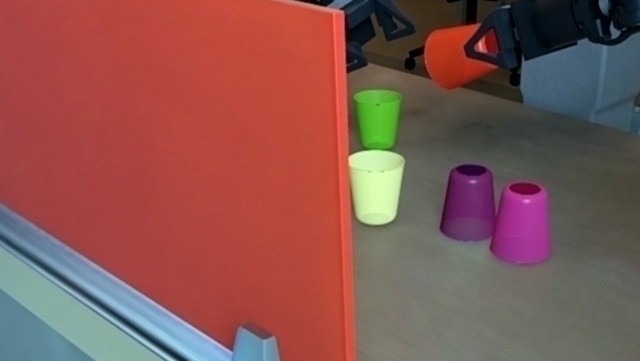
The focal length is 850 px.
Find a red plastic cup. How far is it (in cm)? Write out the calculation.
Position in the image: (452, 69)
Endpoints: (446, 28), (468, 81)
Apparent size = sqrt((468 - 446)^2 + (81 - 28)^2) = 57 px
Physical size: about 7.1 cm
Distance from the camera = focal length * physical size / apparent size = 850 * 7.1 / 57 = 105.9 cm
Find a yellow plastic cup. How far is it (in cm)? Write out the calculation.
Position in the image: (367, 180)
Endpoints: (376, 150), (376, 224)
Apparent size = 224 - 150 = 74 px
Physical size: about 10.5 cm
Distance from the camera = focal length * physical size / apparent size = 850 * 10.5 / 74 = 120.6 cm
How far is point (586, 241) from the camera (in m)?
1.113
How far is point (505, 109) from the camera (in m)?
1.607
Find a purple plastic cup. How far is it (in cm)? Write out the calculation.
Position in the image: (465, 203)
Endpoints: (464, 241), (478, 165)
Apparent size = sqrt((478 - 464)^2 + (241 - 165)^2) = 77 px
Physical size: about 10.1 cm
Distance from the camera = focal length * physical size / apparent size = 850 * 10.1 / 77 = 111.5 cm
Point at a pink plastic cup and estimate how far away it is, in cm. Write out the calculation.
Position in the image: (525, 202)
Endpoints: (519, 182), (519, 263)
Apparent size = 263 - 182 = 81 px
Physical size: about 10.0 cm
Distance from the camera = focal length * physical size / apparent size = 850 * 10.0 / 81 = 104.9 cm
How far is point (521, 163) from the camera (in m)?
1.358
